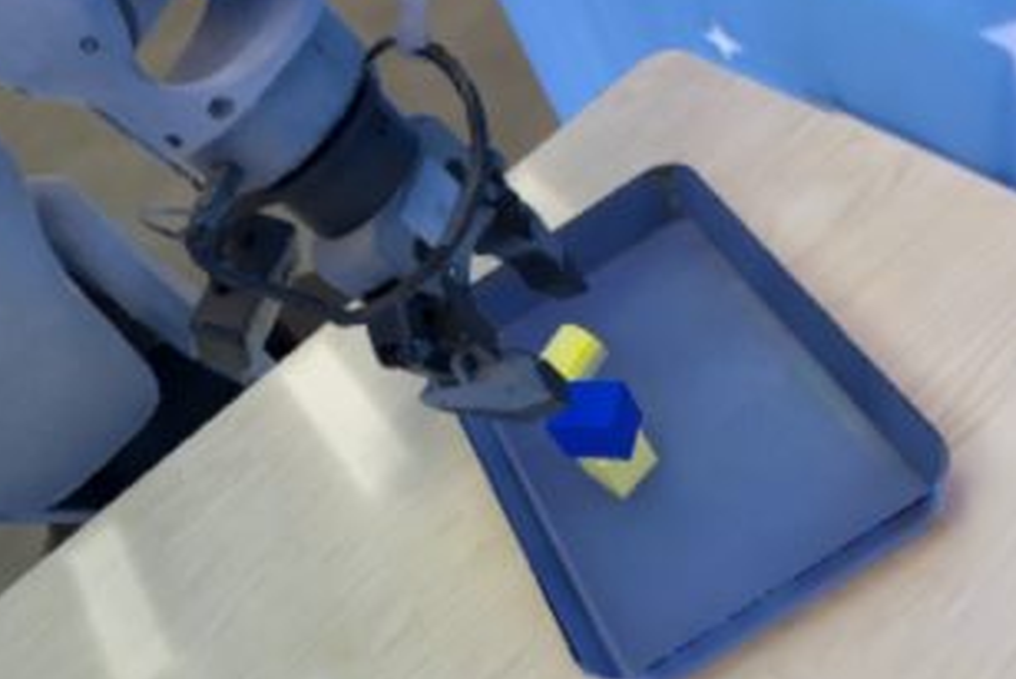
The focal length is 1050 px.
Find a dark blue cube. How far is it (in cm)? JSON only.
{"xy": [594, 405], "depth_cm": 50.7}
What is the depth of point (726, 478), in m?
0.527
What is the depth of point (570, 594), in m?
0.523
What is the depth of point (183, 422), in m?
1.097
